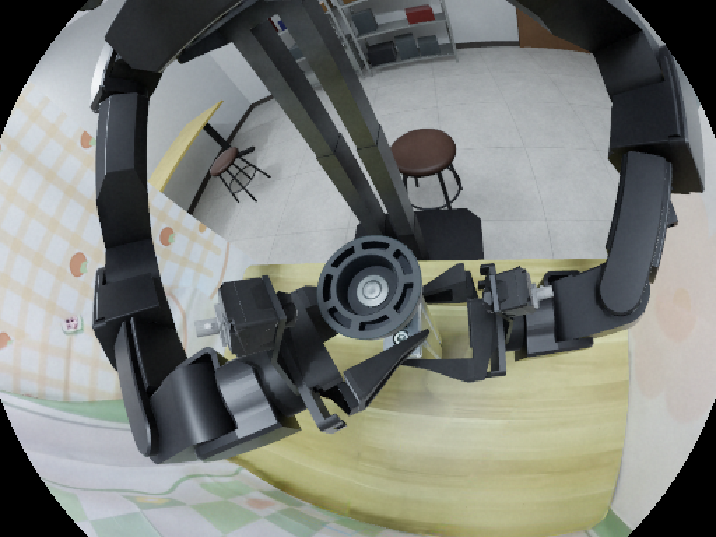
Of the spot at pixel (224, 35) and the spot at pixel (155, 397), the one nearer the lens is the spot at pixel (155, 397).
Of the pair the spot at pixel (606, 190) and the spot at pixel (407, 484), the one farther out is the spot at pixel (606, 190).
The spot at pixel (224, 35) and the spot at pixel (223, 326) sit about 45cm from each other.
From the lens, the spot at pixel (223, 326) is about 10cm away.
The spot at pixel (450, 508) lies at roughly 33cm from the camera.
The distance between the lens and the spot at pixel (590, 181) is 112cm.
